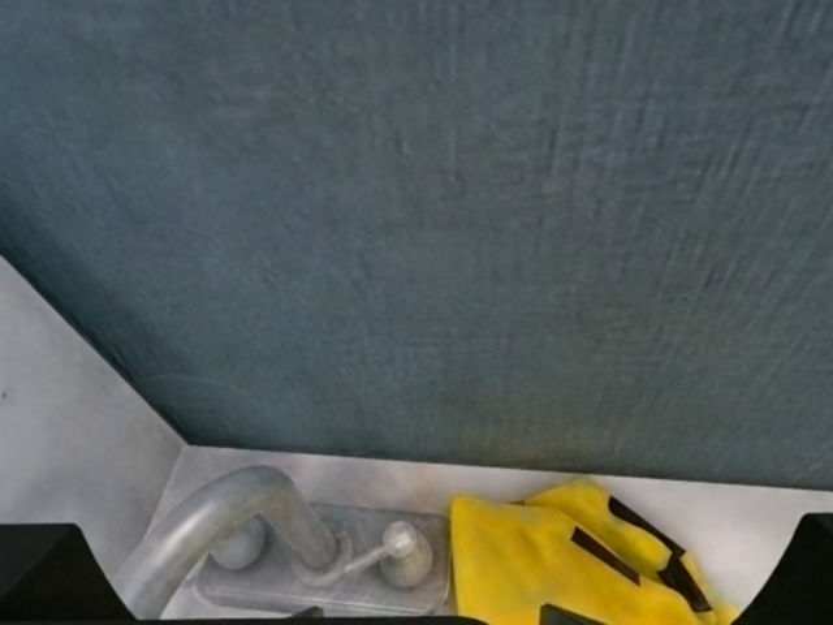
Given the spout and the tap handle at pixel (x=404, y=546), the closer one to the gripper is the spout.
Relative to the end effector, pixel (x=158, y=26) falls on the left.
Aiming the tool tip at pixel (x=111, y=276) without moving forward requires 5.5 in left and 2.7 in up.
Measured from the fingertips in the gripper frame, pixel (x=238, y=222) lies 2.8 in left, 3.8 in up and 3.3 in forward.
The forward distance from the fingertips along the gripper's axis to pixel (x=111, y=276) is 4.3 in.
In the eye-in-hand camera, the up/down gap between the gripper's aim and pixel (x=158, y=26) is 6.1 in up.
Pixel (x=158, y=26) is at a depth of 5.4 in.
